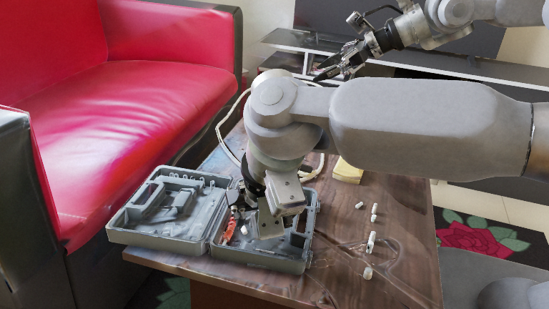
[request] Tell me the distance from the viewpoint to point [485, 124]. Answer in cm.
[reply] Seen from the camera, point [485, 124] lies at a depth of 35.1cm.
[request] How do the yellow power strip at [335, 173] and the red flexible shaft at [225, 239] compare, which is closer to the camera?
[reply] Comparing the yellow power strip at [335, 173] with the red flexible shaft at [225, 239], the nearer to the camera is the red flexible shaft.
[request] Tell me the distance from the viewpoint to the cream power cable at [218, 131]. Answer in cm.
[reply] In this image, the depth of the cream power cable at [218, 131] is roughly 105.0cm.
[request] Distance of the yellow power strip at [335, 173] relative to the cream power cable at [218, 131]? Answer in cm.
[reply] The vector from the cream power cable at [218, 131] to the yellow power strip at [335, 173] has a length of 33.7cm.
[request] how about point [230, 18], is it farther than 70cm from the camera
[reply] yep
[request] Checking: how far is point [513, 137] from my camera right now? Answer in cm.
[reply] From where the picture was taken, point [513, 137] is about 35.3cm away.
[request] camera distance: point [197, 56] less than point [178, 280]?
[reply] nope
